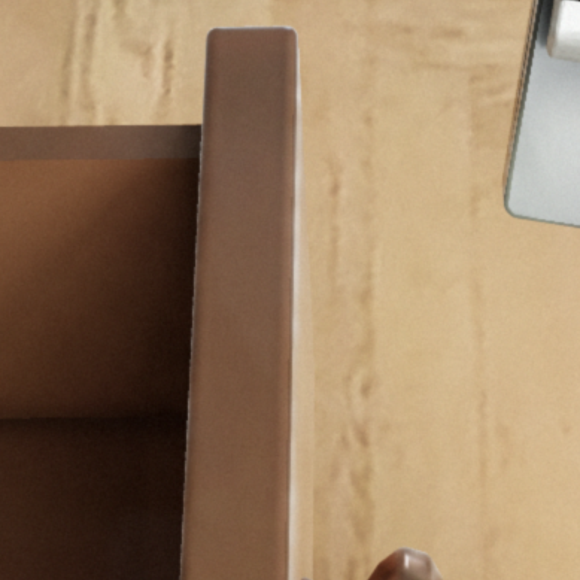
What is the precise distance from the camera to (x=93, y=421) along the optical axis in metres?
0.503

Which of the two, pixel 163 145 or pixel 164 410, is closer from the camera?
pixel 163 145

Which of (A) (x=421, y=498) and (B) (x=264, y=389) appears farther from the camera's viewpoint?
(A) (x=421, y=498)

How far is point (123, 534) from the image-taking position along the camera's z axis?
0.486 meters

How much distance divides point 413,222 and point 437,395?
0.343ft

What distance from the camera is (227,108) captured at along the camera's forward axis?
0.430 metres

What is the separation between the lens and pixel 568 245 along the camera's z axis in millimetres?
1225

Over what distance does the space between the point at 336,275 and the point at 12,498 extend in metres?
0.733

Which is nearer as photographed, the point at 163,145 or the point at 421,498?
the point at 163,145

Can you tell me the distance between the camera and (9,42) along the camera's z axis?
1.324 m

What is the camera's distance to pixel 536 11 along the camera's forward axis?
383mm

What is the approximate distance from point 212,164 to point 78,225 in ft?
0.149

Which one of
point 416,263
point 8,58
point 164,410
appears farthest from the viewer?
point 8,58

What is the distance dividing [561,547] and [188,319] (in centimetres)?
66.3

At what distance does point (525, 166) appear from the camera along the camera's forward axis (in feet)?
1.277

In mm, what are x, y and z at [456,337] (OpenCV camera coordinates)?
(78, 22, 1193)

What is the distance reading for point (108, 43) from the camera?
132.1 cm

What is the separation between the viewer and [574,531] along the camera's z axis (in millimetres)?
1123

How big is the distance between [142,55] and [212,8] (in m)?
0.049

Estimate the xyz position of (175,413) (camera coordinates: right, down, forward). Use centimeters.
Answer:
(-2.3, 2.4, 50.2)

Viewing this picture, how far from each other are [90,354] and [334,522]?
65.3 centimetres

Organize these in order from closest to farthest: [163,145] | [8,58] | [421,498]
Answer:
1. [163,145]
2. [421,498]
3. [8,58]

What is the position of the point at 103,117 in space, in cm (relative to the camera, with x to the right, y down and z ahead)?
(-9.4, -8.7, 128.9)
